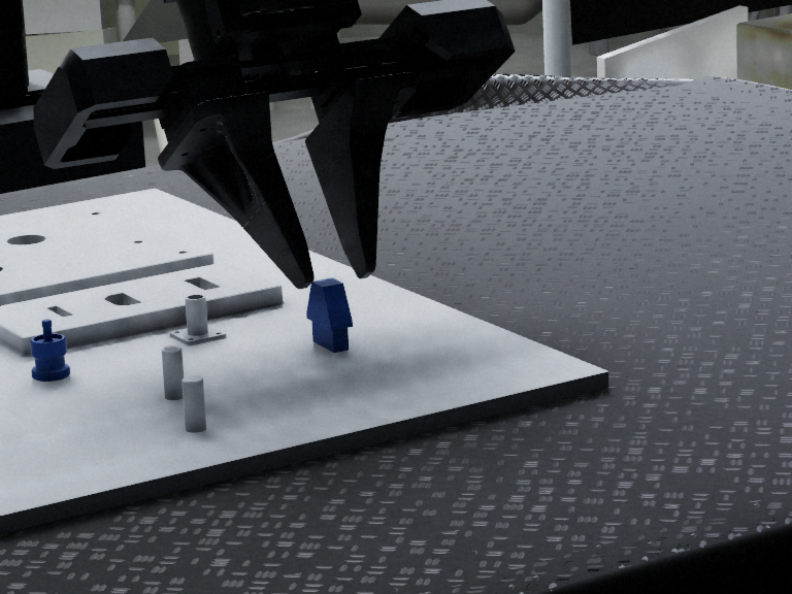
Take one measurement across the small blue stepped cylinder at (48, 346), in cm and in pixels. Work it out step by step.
Real span ~ 2.4 cm
Opposite edges: (48, 318), (50, 381)
Span in pixels = sqrt((50 - 48)**2 + (381 - 318)**2) = 63 px
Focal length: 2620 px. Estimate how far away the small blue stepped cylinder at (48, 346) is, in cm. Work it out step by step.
Distance from the camera = focal length * real span / span in pixels = 2620 * 2.4 / 63 = 99.8 cm
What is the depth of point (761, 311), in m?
1.065
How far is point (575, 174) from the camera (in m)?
1.310
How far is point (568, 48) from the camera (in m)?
2.397
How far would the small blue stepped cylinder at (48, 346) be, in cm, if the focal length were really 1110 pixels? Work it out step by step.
Distance from the camera = focal length * real span / span in pixels = 1110 * 2.4 / 63 = 42.3 cm
